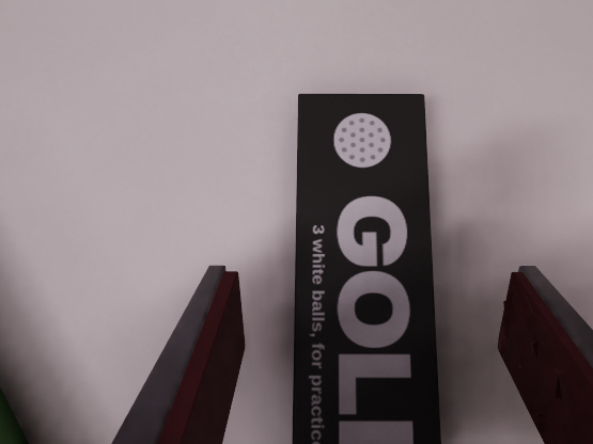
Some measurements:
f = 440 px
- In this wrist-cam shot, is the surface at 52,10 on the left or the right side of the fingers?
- left
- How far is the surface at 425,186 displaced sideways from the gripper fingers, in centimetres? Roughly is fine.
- right by 2 cm
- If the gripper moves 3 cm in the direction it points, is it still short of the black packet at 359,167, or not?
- yep
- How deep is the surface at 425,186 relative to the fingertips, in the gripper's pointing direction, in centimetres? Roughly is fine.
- 4 cm
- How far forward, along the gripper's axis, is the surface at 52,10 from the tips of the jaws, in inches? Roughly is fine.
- 5 in
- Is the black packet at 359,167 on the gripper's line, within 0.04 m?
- yep
